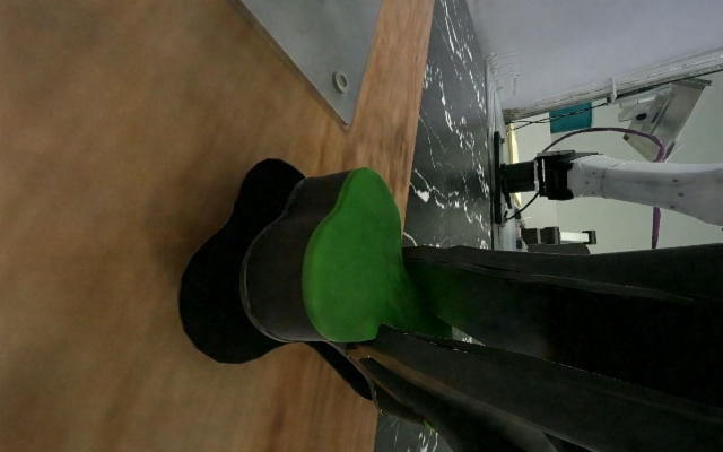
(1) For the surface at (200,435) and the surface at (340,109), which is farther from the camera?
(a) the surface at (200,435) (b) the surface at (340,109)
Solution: b
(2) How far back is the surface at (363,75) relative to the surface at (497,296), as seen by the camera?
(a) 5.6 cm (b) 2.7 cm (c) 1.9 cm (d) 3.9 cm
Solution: a
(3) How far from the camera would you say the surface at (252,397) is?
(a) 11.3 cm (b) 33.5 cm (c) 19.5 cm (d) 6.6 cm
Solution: d
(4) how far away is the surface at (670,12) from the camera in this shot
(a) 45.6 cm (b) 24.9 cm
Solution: a
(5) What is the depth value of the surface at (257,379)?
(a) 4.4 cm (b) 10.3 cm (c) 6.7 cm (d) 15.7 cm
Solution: c
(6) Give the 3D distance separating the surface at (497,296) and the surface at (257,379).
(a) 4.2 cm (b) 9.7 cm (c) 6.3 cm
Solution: c
